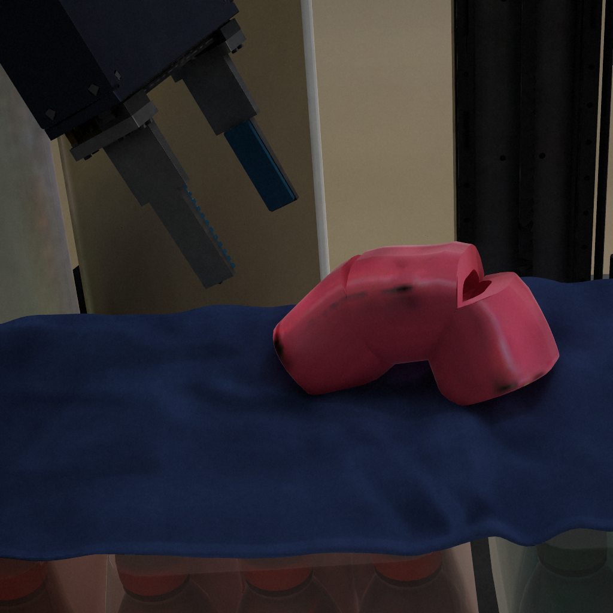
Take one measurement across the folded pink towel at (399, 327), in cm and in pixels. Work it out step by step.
Actual size ≈ 14.2 cm
Endpoints: (273, 336), (545, 317)
Apparent size = √((545 − 273)² + (336 − 317)²) = 273 px
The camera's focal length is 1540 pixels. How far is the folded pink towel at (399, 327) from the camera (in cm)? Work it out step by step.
Depth = focal length × actual size / apparent size = 1540 × 14.2 / 273 = 80.1 cm
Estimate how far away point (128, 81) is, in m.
0.69
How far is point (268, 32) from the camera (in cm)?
181.9
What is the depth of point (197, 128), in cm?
173.2
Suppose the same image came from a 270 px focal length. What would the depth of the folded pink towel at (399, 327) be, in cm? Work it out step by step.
Depth = focal length × actual size / apparent size = 270 × 14.2 / 273 = 14.0 cm
